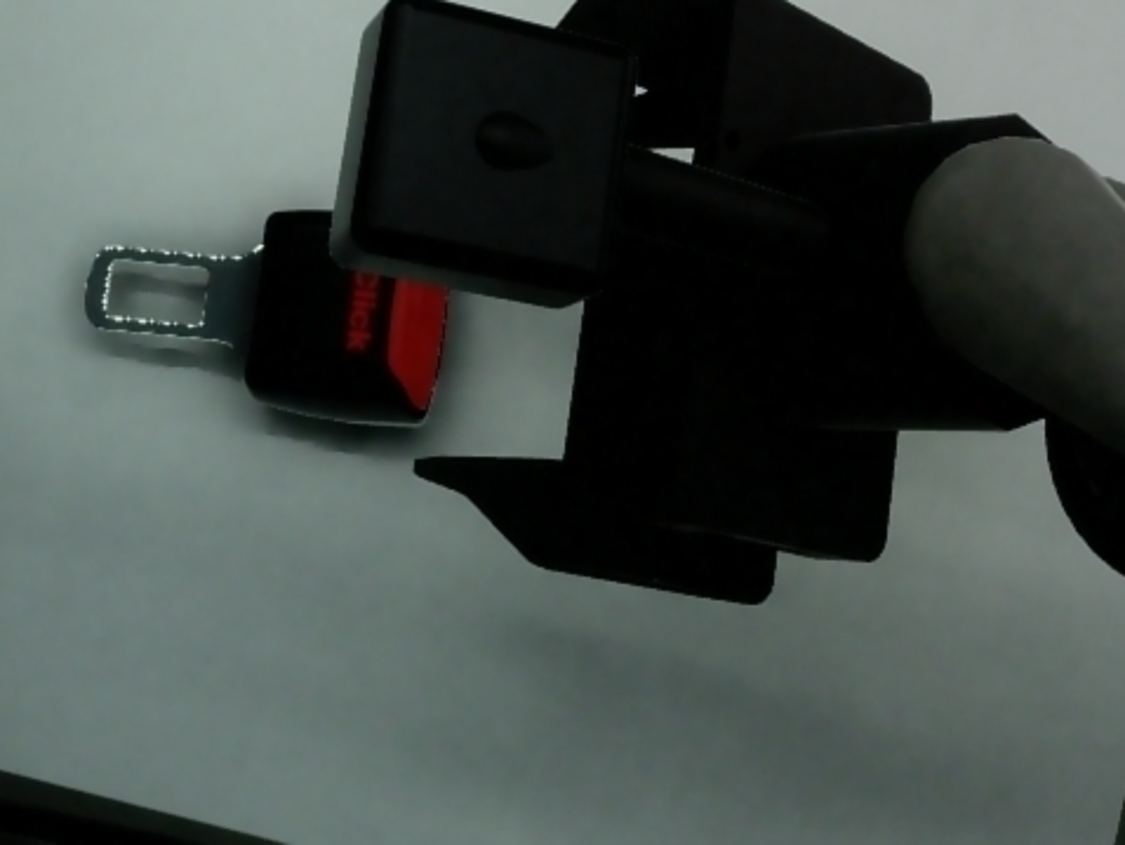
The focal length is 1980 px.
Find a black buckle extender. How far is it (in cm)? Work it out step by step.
Location: (358, 328)
Edge pixels: (89, 266), (444, 337)
Apparent size = √((444 − 89)² + (337 − 266)²) = 362 px
Actual size ≈ 8.9 cm
Distance from the camera = focal length × actual size / apparent size = 1980 × 8.9 / 362 = 48.7 cm
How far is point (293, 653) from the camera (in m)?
0.496
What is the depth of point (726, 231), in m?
0.332
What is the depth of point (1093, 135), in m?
0.551
